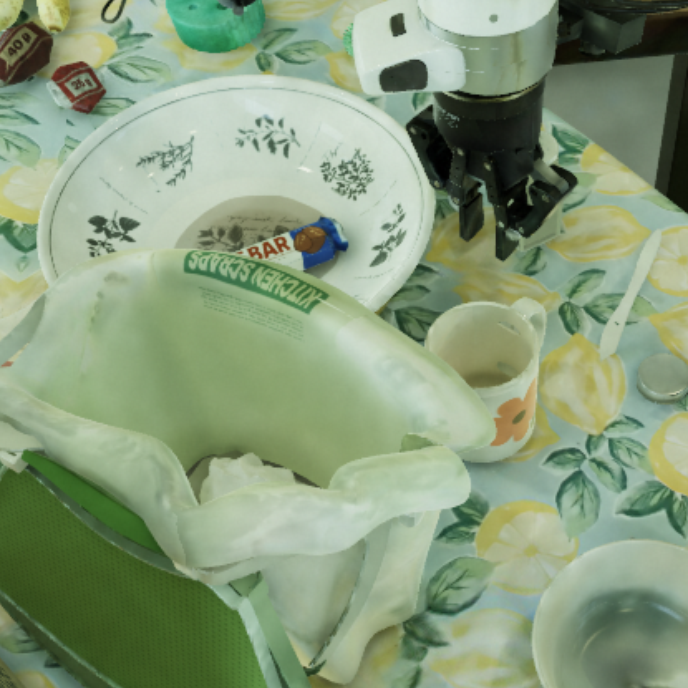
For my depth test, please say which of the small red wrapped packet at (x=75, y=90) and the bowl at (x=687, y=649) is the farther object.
the small red wrapped packet

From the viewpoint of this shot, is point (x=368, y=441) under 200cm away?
yep

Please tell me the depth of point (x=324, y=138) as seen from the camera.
approx. 113.1cm

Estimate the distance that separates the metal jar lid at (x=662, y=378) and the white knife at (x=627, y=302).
approx. 8.6cm

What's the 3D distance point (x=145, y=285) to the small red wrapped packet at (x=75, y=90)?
approx. 45.9cm

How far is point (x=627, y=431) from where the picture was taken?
approx. 95.3cm

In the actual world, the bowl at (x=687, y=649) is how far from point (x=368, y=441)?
approx. 25.9cm

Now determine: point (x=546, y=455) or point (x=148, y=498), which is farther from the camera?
point (x=546, y=455)

